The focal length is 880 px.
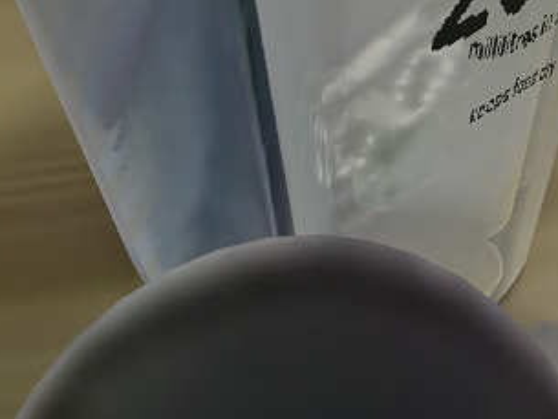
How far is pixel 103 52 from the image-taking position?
145 mm

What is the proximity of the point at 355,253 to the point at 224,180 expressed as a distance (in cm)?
9.8

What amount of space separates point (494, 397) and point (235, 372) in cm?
1.8

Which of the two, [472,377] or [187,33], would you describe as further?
[187,33]

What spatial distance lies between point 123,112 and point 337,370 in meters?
0.104

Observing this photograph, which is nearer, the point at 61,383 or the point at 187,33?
the point at 61,383

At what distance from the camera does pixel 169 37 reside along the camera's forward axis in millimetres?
136

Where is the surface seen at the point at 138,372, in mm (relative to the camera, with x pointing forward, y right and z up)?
(61, -10, -11)

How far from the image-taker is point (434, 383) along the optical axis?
6.0cm

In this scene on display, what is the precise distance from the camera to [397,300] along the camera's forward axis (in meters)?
0.064

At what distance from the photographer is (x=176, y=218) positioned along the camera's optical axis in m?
0.175

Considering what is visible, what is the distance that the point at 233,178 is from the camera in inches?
6.44

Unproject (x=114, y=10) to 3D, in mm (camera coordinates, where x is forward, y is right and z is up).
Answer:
(135, -24, 29)

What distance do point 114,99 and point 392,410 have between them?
10.7 cm

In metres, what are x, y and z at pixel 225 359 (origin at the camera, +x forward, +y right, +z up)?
(0.061, -0.004, -0.011)

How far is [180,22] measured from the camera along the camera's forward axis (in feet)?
0.440

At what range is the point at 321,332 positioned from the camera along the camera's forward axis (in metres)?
0.062

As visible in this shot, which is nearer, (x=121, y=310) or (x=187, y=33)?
(x=121, y=310)

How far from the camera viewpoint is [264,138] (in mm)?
169
